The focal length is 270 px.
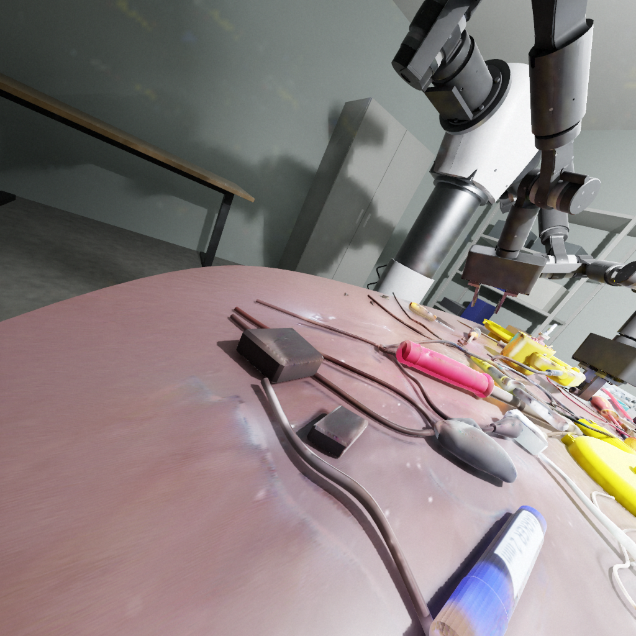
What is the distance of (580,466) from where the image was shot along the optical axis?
0.318m

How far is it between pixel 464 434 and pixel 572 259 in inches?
39.88

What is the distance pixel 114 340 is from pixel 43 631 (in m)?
0.131

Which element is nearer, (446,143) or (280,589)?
(280,589)

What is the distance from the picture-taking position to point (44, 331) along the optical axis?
5.91 inches

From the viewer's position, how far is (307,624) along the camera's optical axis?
94 mm

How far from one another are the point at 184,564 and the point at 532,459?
0.332 m

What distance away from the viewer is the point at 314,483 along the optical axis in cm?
14.3

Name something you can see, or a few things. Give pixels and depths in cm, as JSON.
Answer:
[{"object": "dark grey block", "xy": [271, 358], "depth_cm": 19.3}, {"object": "white socket adapter", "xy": [537, 443], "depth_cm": 28.3}, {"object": "blue marker", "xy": [519, 529], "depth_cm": 15.7}, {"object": "grey oval casing", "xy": [466, 448], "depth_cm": 20.9}, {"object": "red large soldering iron", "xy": [454, 372], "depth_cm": 34.1}]

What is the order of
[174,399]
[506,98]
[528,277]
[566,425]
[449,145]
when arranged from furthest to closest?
[449,145] → [506,98] → [528,277] → [566,425] → [174,399]

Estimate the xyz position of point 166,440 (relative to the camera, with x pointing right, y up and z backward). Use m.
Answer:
(-0.072, -0.059, -0.128)

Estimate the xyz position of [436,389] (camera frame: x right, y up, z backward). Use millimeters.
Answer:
(146, -87, -328)

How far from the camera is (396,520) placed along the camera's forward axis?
145mm

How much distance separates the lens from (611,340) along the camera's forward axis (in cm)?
63.0

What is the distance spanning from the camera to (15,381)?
12.1 cm

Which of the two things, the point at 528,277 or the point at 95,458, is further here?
the point at 528,277

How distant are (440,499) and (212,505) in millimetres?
142

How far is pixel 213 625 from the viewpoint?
8.4cm
